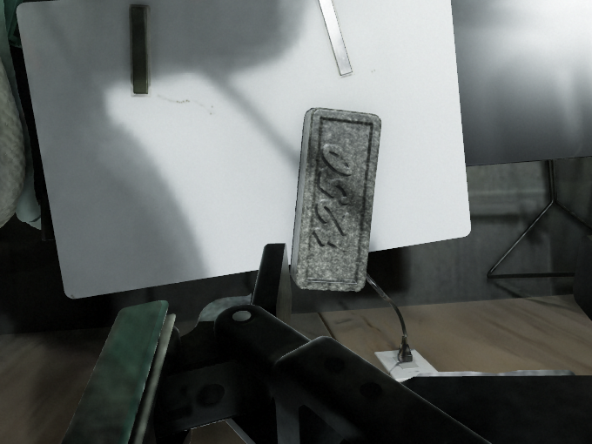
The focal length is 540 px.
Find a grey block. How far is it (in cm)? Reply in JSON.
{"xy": [350, 157], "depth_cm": 37.2}
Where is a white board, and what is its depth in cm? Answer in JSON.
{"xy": [173, 123], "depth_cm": 37.4}
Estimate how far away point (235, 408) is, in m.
0.115
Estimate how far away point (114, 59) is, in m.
0.363
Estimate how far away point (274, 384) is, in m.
0.098
